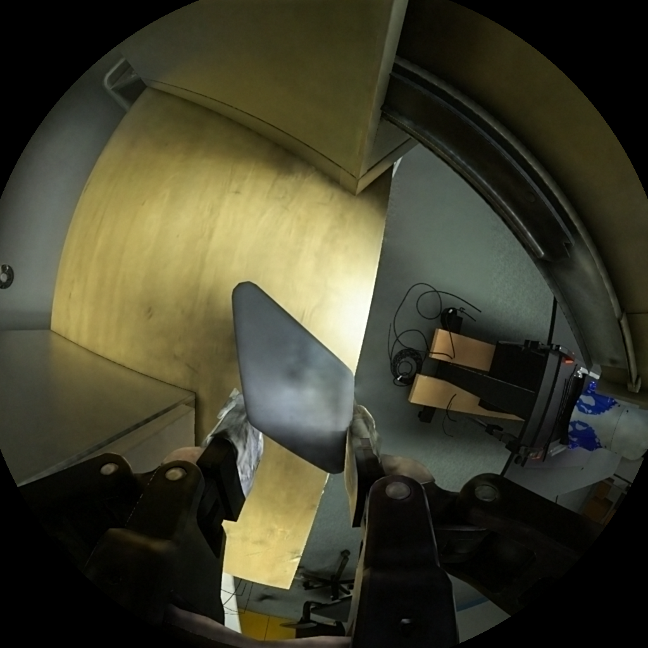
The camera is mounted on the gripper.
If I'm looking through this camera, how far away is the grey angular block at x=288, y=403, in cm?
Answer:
6.9 cm
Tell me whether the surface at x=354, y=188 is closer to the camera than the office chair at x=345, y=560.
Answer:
yes
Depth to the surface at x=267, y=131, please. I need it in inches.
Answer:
9.9 in
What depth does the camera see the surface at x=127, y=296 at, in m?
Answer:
0.275 m
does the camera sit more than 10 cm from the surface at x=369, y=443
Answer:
no
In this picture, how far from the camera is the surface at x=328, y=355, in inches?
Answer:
2.8 in
